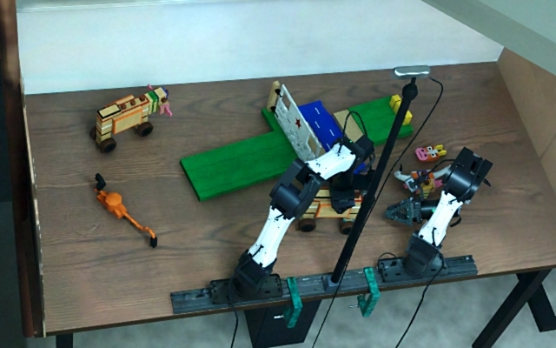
3D dist the gate @ (301,127) to the orange wooden toy @ (118,207):
0.6 meters
the green board @ (267,150) depth estimate:
3.1 meters
est. distance the surface at (389,226) to the green board @ (267,150):
0.4 meters
camera range to the surface at (389,226):
3.0 meters
estimated depth of the gate @ (301,127):
3.0 meters
